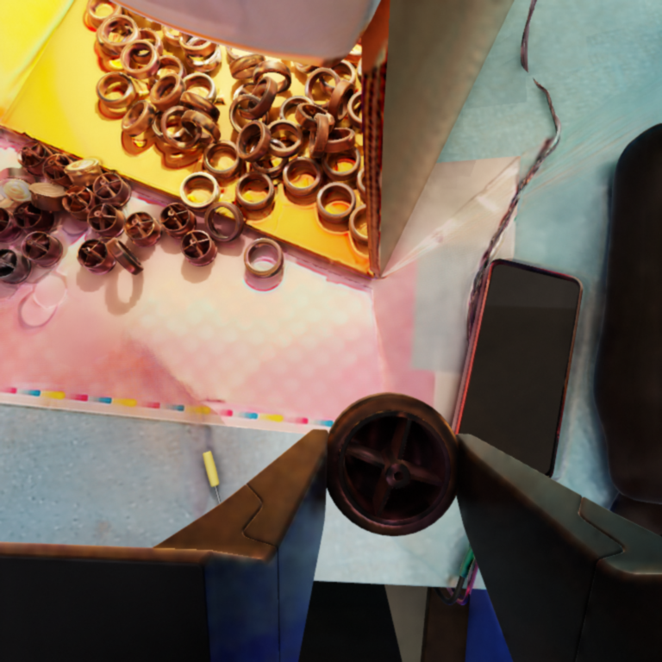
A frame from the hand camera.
depth at the ring at column 186, row 181 (m) = 0.358
Euclidean distance the phone at column 528, row 352 to the spoked hub at column 385, row 466 (m) = 0.271
the phone at column 528, row 352/the spoked hub at column 385, row 466 closer to camera = spoked hub
depth of the point at column 559, row 625 (m) = 0.061
distance from camera to the point at column 510, row 606 (m) = 0.075
